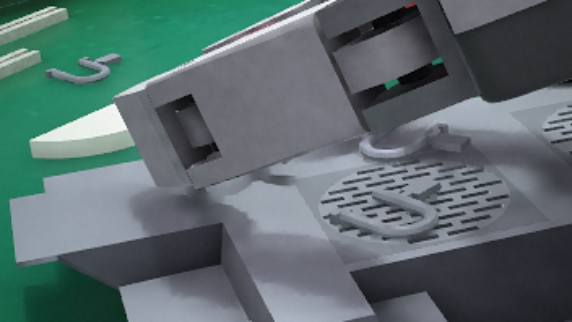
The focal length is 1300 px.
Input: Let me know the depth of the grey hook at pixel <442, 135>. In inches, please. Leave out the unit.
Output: 19.1
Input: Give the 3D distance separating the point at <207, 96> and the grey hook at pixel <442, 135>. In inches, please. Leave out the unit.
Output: 5.0
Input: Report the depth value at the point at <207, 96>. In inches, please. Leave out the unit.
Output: 15.3
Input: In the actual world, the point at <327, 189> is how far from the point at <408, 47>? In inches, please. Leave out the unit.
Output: 4.9
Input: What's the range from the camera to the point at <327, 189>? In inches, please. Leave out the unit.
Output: 18.2
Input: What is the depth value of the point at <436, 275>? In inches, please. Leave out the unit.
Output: 16.2
